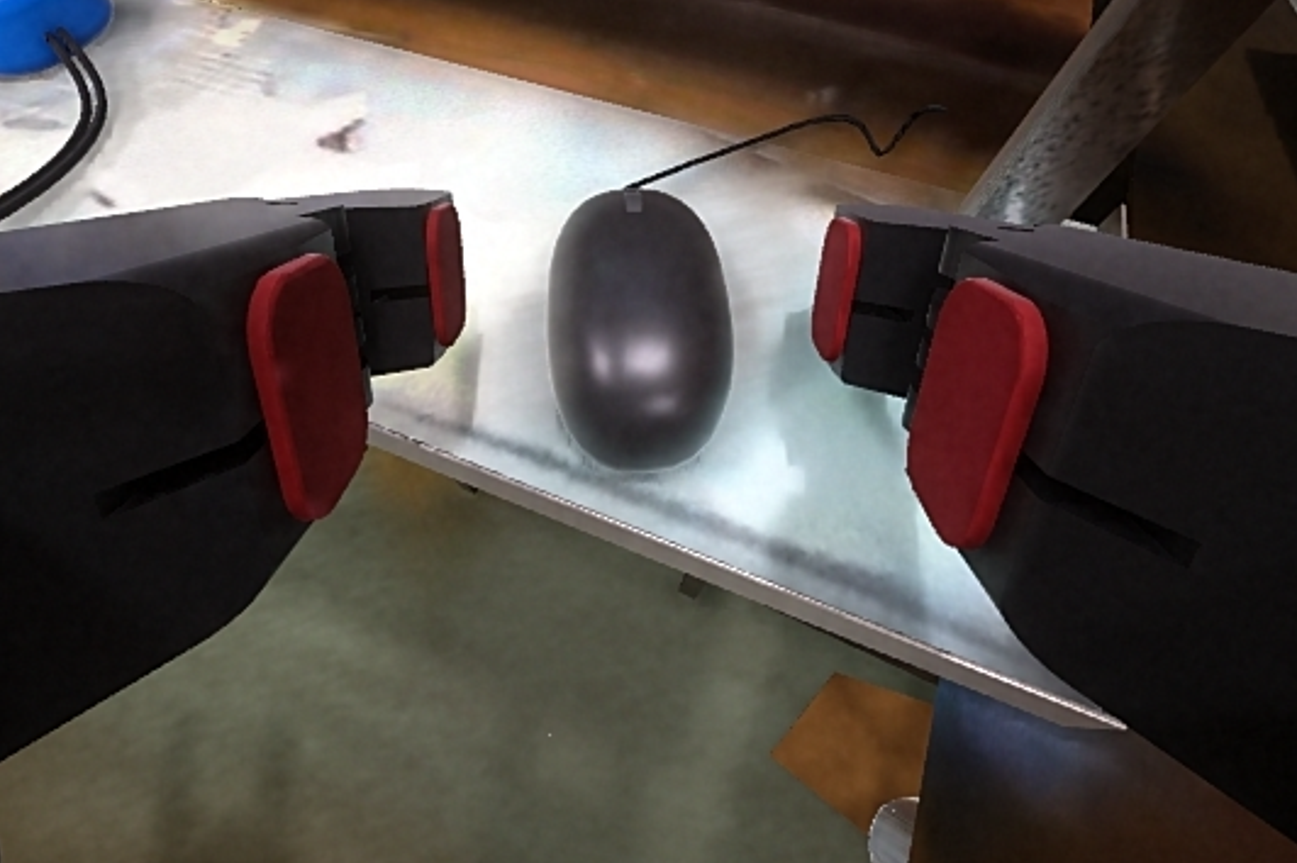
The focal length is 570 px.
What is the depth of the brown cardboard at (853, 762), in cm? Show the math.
Actual size ≈ 22.2 cm
Endpoints: (824, 799), (906, 696)
Apparent size = √((906 - 824)² + (799 - 696)²) = 132 px
Depth = focal length · actual size / apparent size = 570 · 22.2 / 132 = 95.9 cm
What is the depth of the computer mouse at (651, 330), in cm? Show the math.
Actual size ≈ 5.5 cm
Endpoints: (546, 330), (733, 330)
Apparent size = 733 - 546 = 187 px
Depth = focal length · actual size / apparent size = 570 · 5.5 / 187 = 16.8 cm
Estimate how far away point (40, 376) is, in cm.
4.7
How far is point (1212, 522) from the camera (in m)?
0.049
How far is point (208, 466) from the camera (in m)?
0.062
